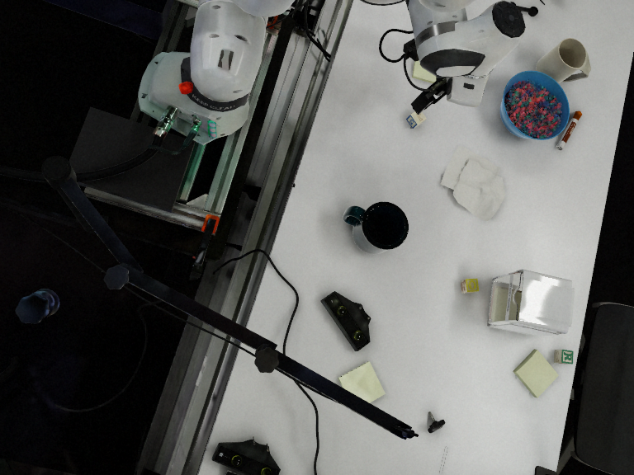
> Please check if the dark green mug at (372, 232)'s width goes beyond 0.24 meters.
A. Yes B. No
B. No
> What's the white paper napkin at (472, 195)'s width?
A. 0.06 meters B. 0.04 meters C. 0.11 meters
C. 0.11 meters
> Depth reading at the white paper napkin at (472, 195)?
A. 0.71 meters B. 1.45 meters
B. 1.45 meters
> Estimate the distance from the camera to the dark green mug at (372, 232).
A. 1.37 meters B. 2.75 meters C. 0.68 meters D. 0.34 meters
A. 1.37 meters
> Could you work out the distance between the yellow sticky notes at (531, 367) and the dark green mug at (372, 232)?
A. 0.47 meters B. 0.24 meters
A. 0.47 meters
